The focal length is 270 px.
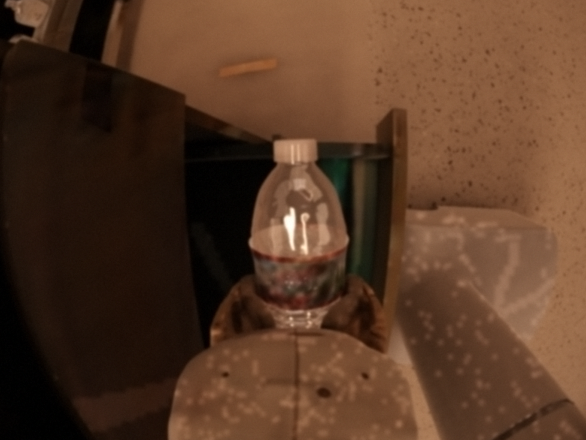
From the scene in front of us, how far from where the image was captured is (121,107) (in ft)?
0.40

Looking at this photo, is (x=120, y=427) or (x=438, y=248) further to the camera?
(x=438, y=248)

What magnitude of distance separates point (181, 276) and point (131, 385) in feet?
0.32

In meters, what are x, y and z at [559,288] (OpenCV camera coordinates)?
(1.118, 0.292, 0.683)

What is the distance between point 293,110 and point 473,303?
677mm

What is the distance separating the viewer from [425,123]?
68.9 cm

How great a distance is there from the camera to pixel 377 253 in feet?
1.33

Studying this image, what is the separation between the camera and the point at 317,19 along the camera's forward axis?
2.215 feet

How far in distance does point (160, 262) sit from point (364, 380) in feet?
0.51

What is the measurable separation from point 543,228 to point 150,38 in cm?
140.4

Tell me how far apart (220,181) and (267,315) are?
0.37 metres

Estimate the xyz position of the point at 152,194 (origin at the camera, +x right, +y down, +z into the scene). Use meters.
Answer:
(-0.094, -0.017, 0.161)

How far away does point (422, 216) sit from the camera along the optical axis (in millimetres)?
550

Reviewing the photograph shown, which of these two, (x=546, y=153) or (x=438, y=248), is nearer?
(x=438, y=248)

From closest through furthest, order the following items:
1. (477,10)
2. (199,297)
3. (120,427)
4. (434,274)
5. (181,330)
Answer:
(120,427)
(181,330)
(434,274)
(199,297)
(477,10)

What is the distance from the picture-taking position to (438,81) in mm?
655

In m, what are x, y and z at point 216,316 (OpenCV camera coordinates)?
(-0.041, 0.051, 0.130)

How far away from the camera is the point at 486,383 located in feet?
0.61

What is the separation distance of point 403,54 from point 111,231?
0.86m

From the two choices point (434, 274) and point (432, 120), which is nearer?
point (434, 274)

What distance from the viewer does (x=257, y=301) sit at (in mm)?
146

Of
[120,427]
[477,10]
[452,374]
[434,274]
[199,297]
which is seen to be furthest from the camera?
[477,10]

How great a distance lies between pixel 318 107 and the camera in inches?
28.84
